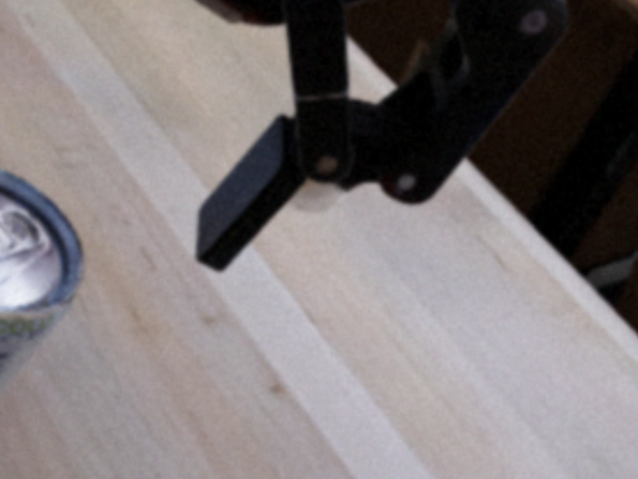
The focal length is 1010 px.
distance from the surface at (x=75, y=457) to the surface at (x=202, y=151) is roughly 20.9 cm
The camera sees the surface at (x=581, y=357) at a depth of 52.4 cm.
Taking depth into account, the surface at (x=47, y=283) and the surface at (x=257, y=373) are 18.7 cm apart.
